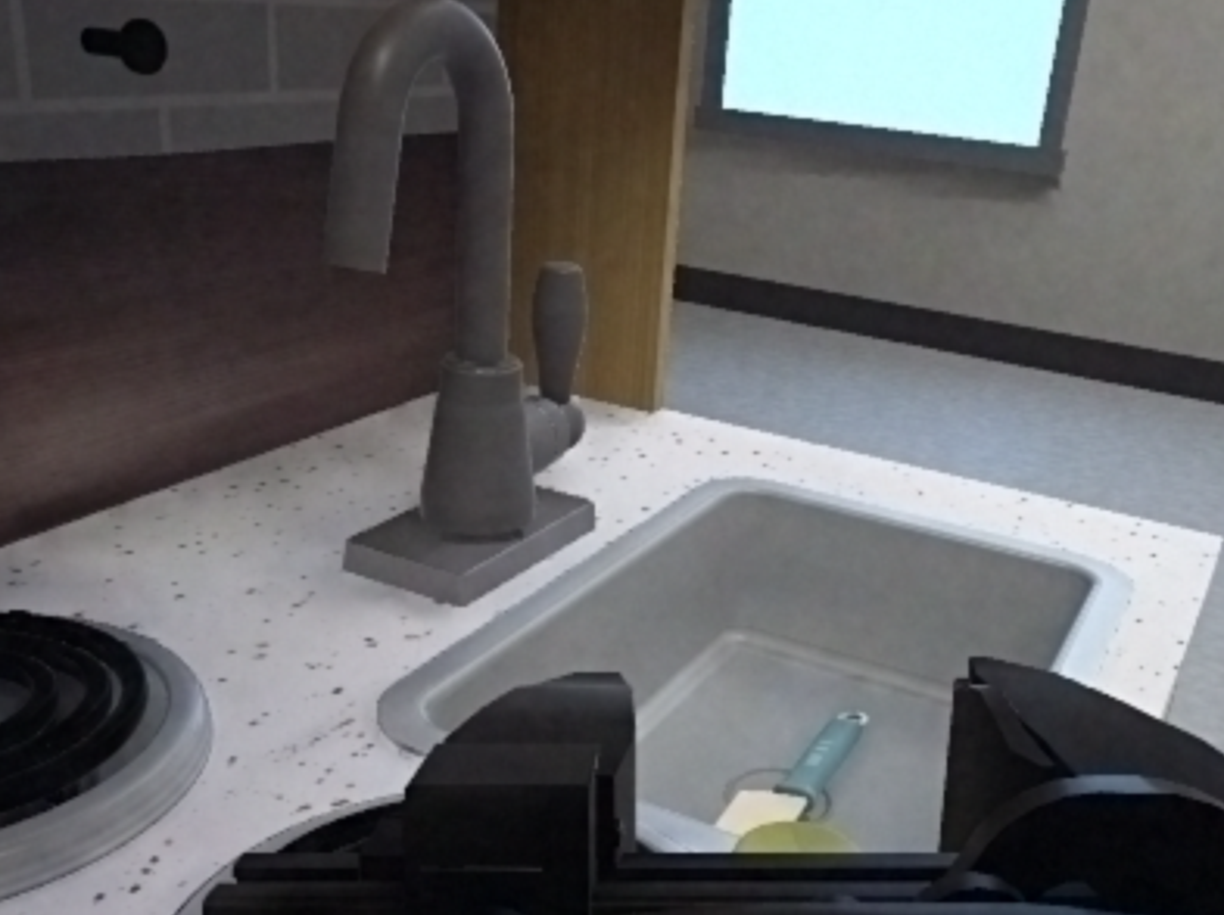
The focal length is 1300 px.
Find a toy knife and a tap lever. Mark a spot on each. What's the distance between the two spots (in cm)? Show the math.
Toy knife: pixel (845, 736), depth ≈ 49.9 cm
Tap lever: pixel (555, 290), depth ≈ 49.2 cm
Offset across the image ≈ 20.3 cm
Depth offset = 49.9 - 49.2 = 0.7 cm
Total distance = √(offset across the image² + depth offset²) = √(20.3² + 0.7²) = 20.3 cm
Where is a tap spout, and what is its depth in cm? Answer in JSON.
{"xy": [484, 200], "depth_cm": 43.4}
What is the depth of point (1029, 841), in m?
0.091
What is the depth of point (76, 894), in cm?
29.6
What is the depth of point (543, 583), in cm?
46.9
